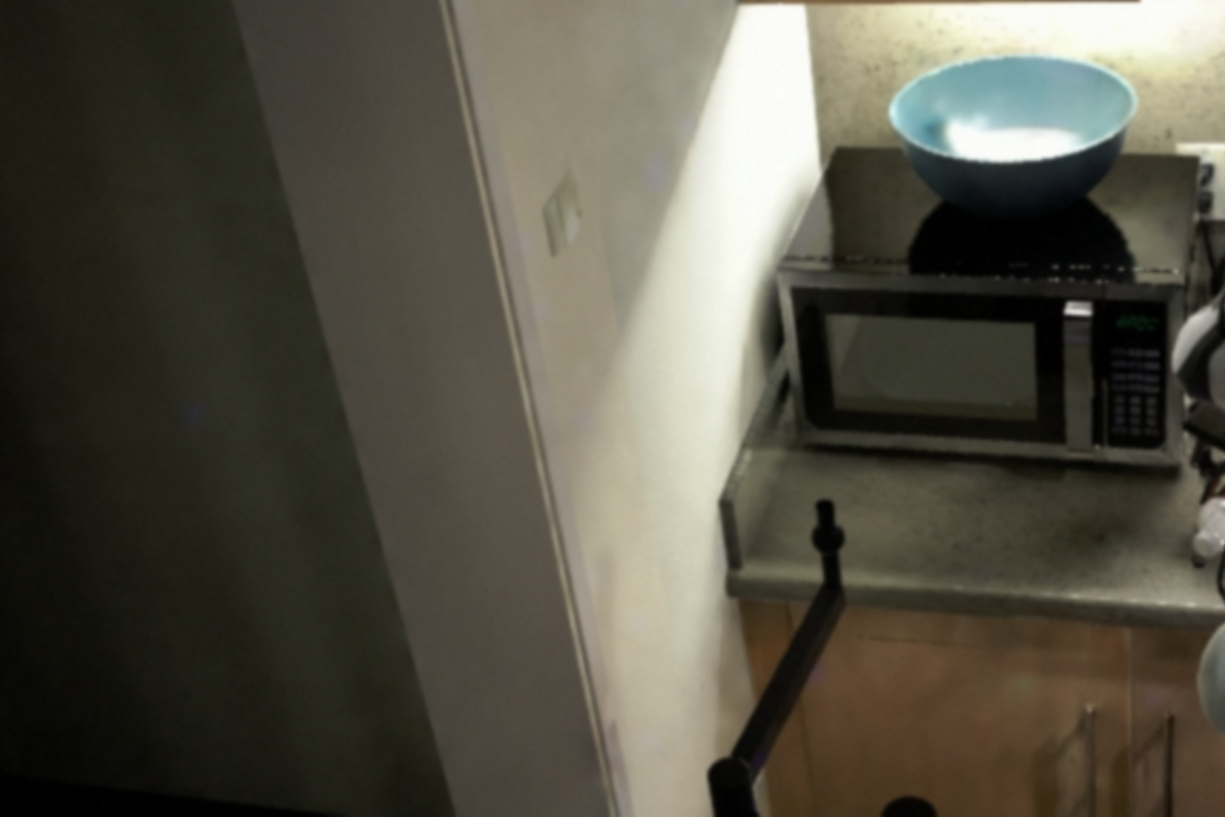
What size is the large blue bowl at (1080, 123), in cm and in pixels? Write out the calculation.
Real size: about 26.5 cm
Edge pixels: (898, 138), (1125, 138)
Size in the image = 1125 - 898 = 227 px
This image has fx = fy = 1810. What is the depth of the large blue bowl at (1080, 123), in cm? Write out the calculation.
Distance = focal length * real size / size in the image = 1810 * 26.5 / 227 = 211.3 cm
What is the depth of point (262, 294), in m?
2.444
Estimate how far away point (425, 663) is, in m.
1.714
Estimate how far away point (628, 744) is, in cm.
179.9
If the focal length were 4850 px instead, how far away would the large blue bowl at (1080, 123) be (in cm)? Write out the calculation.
Distance = focal length * real size / size in the image = 4850 * 26.5 / 227 = 566.2 cm
